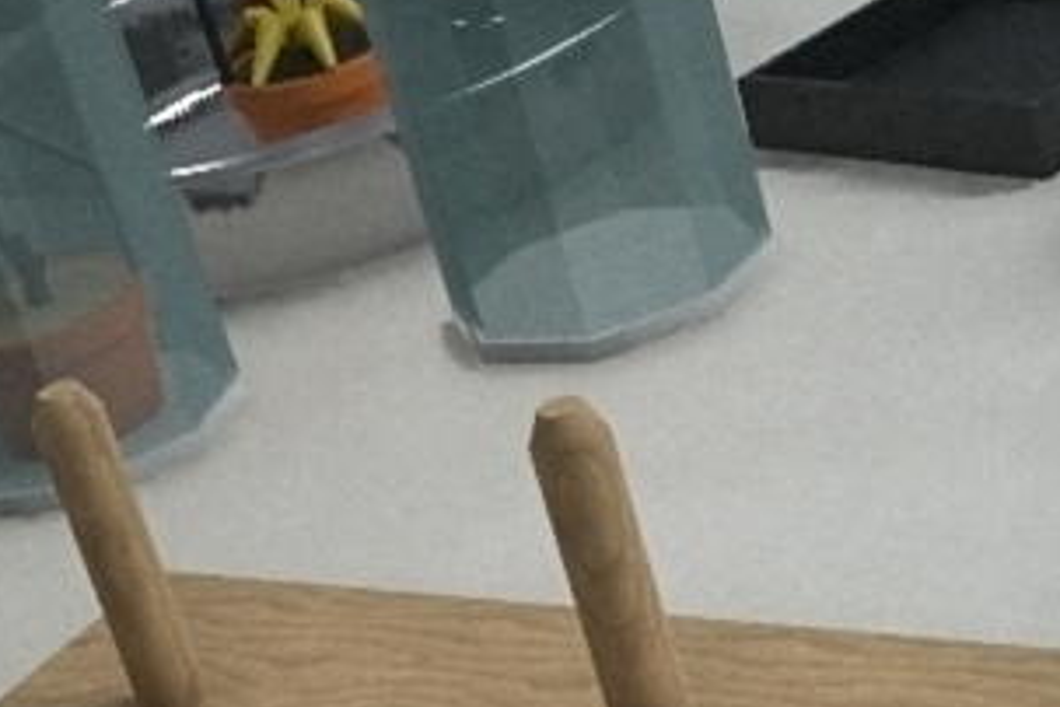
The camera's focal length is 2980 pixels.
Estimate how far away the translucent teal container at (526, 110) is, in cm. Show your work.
Physical size: about 8.0 cm
Opposite edges: (400, 143), (726, 60)
Apparent size = sqrt((726 - 400)^2 + (143 - 60)^2) = 336 px
Distance from the camera = focal length * physical size / apparent size = 2980 * 8.0 / 336 = 71.0 cm
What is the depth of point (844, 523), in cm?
60.4
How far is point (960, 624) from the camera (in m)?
0.555
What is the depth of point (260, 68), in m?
0.863
